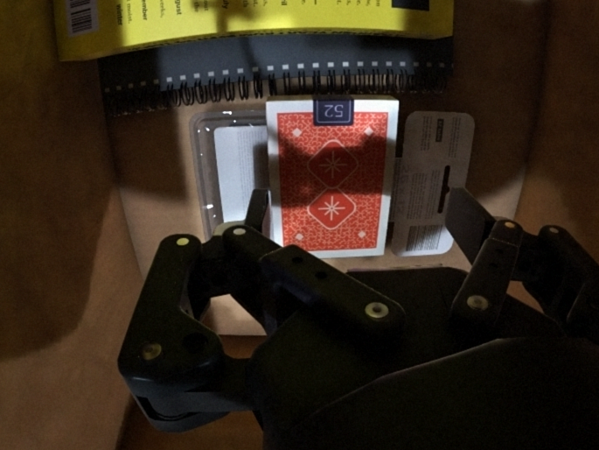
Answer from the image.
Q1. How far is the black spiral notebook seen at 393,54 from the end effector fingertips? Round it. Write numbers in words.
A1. Three inches

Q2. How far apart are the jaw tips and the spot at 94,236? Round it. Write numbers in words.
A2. Six inches

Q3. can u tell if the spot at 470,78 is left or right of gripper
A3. Right

